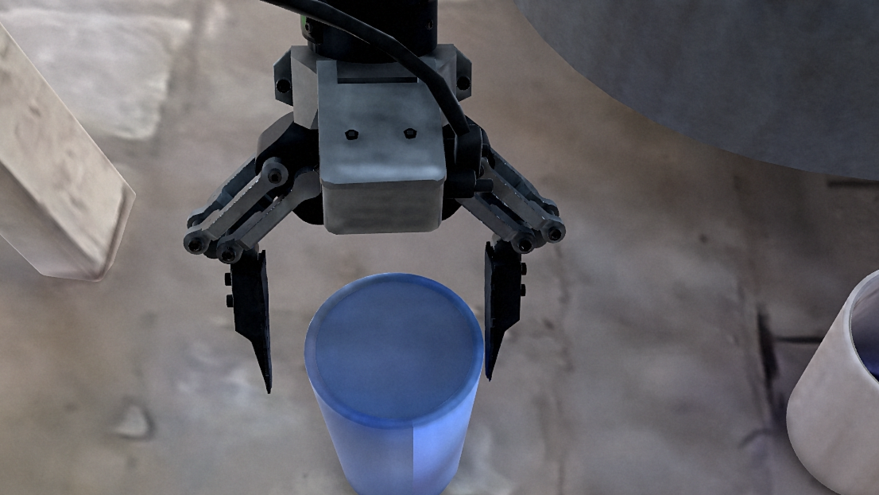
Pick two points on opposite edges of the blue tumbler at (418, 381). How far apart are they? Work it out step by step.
True span: about 7.3 cm
Edge pixels: (323, 417), (483, 357)
Apparent span = sqrt((483 - 323)^2 + (417 - 357)^2) = 171 px
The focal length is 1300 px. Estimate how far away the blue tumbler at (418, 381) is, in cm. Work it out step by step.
Distance = focal length * true span / apparent span = 1300 * 7.3 / 171 = 55.5 cm
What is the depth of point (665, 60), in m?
0.623
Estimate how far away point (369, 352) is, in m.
0.549
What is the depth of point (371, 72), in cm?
46.4
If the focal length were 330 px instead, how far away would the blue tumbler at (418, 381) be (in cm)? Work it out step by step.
Distance = focal length * true span / apparent span = 330 * 7.3 / 171 = 14.1 cm
